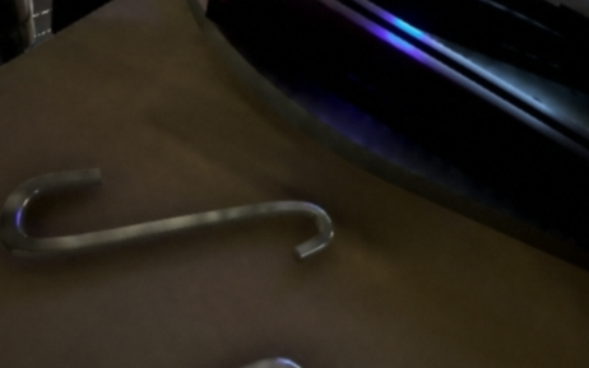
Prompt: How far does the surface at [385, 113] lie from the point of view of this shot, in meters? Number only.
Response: 0.117

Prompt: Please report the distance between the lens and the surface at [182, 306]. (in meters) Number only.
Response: 0.072

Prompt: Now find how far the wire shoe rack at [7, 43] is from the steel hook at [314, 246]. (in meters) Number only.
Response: 0.298

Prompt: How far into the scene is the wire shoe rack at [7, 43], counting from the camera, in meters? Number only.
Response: 0.259

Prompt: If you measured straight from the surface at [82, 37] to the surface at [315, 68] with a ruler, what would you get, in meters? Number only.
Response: 0.072

